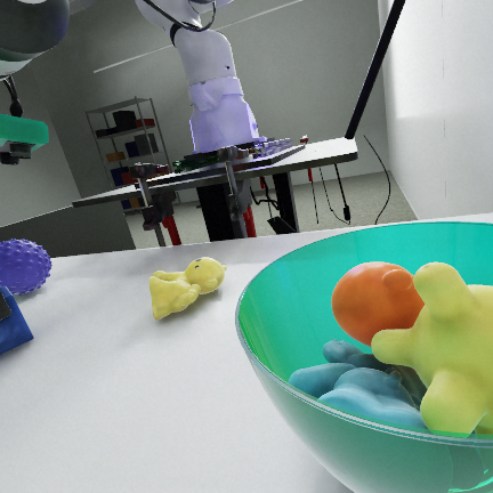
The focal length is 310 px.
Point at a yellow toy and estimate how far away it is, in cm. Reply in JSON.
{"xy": [197, 272], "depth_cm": 33.7}
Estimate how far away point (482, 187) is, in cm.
101.1
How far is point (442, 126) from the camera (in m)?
1.43
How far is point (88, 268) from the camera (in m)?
0.55
